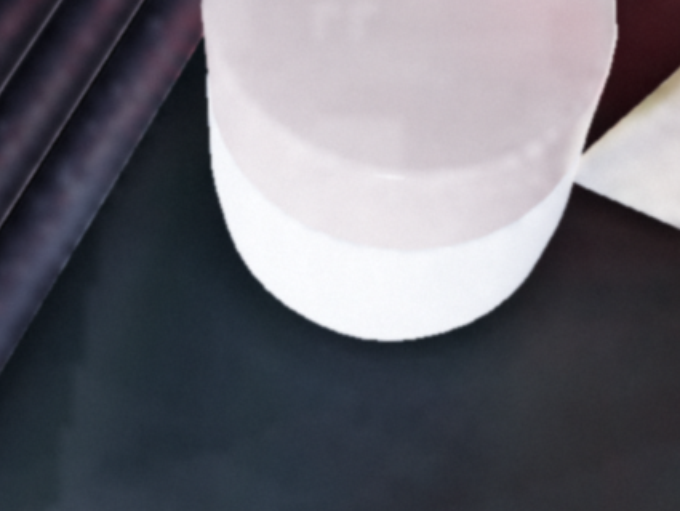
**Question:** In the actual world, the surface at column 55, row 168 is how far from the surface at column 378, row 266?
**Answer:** Roughly 0.047 m.

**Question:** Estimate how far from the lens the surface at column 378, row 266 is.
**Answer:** Roughly 0.136 m.

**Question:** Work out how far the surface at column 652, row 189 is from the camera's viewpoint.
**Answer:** Roughly 0.162 m.

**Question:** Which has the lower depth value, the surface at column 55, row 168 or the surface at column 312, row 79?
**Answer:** The surface at column 312, row 79.

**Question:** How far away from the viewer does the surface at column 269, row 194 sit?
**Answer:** Roughly 0.133 m.

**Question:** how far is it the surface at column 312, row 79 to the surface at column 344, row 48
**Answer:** Roughly 0.004 m.

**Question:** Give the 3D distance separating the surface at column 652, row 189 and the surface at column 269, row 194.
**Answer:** Roughly 0.053 m.

